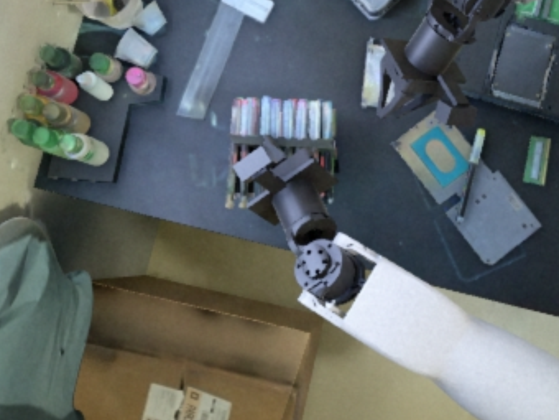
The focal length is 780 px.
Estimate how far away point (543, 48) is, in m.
1.154
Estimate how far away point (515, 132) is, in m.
1.158
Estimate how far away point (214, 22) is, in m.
1.196
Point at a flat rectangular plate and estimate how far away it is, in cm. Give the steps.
Position in the image: (497, 208)
Edges: (470, 189), (515, 246)
Size in the image = √((515 - 470)² + (246 - 189)²) = 73 px
Physical size ≈ 10.4 cm
Depth = focal length × physical size / size in the image = 780 × 10.4 / 73 = 111.1 cm
